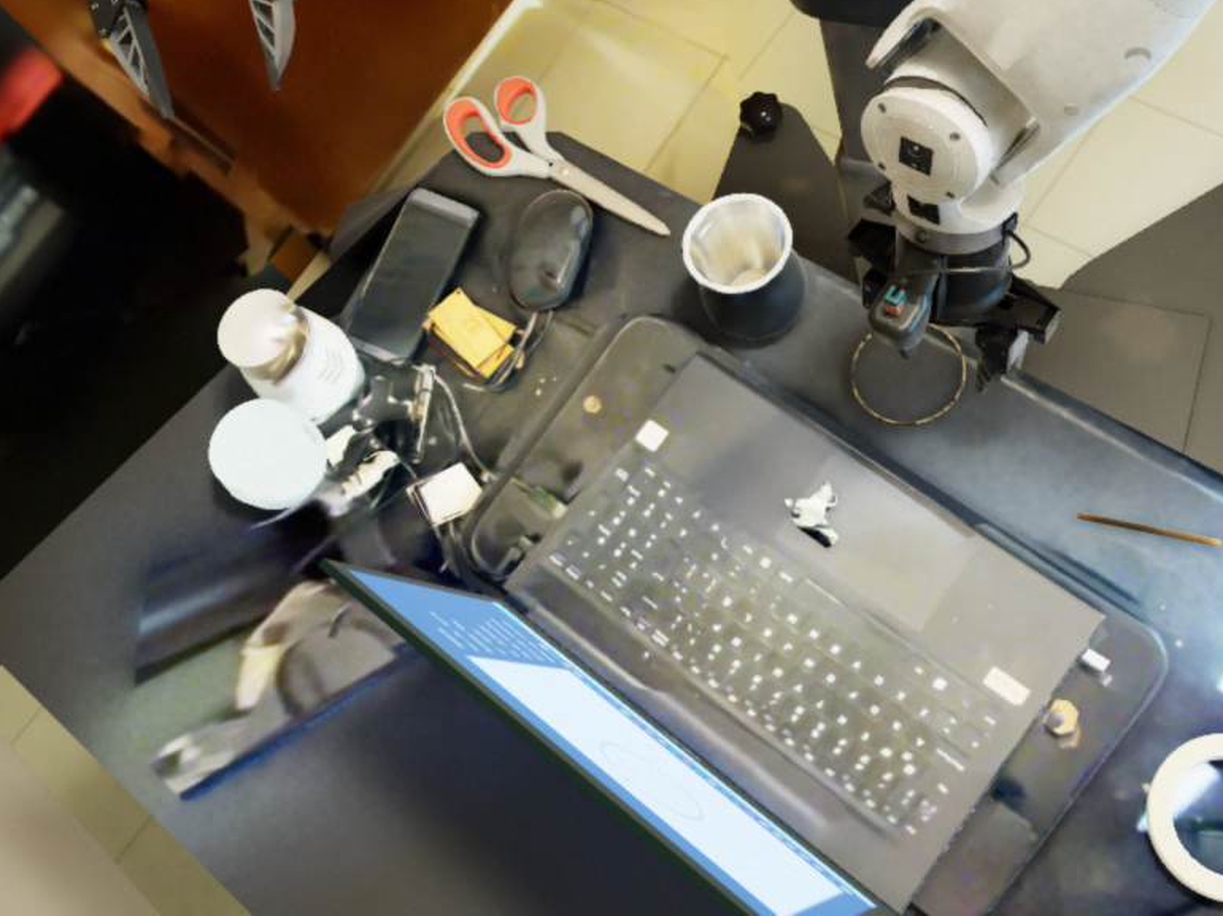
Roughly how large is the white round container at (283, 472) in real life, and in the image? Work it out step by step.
Actual size ≈ 9.1 cm
Endpoints: (227, 412), (307, 493)
Size in pixels = sqrt((307 - 227)^2 + (493 - 412)^2) = 114 px
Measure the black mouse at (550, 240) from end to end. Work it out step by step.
Actual size ≈ 10.7 cm
Endpoints: (528, 307), (567, 190)
Size in pixels = sqrt((567 - 528)^2 + (307 - 190)^2) = 123 px
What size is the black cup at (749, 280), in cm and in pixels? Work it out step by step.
Actual size ≈ 11.5 cm
Endpoints: (721, 196), (768, 336)
Size in pixels = sqrt((768 - 721)^2 + (336 - 196)^2) = 148 px
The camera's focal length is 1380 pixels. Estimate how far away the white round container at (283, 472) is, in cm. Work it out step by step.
Depth = focal length * actual size / size in pixels = 1380 * 9.1 / 114 = 110.2 cm
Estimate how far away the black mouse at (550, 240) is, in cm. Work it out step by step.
Depth = focal length * actual size / size in pixels = 1380 * 10.7 / 123 = 120.0 cm
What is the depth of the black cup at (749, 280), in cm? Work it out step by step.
Depth = focal length * actual size / size in pixels = 1380 * 11.5 / 148 = 107.2 cm
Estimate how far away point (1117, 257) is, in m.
1.84
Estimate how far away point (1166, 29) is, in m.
0.63
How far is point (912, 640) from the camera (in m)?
0.96
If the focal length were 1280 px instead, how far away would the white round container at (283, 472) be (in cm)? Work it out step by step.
Depth = focal length * actual size / size in pixels = 1280 * 9.1 / 114 = 102.2 cm
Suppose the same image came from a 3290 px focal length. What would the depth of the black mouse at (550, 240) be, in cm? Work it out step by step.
Depth = focal length * actual size / size in pixels = 3290 * 10.7 / 123 = 286.2 cm
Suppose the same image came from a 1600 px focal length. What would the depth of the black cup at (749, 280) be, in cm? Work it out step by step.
Depth = focal length * actual size / size in pixels = 1600 * 11.5 / 148 = 124.3 cm
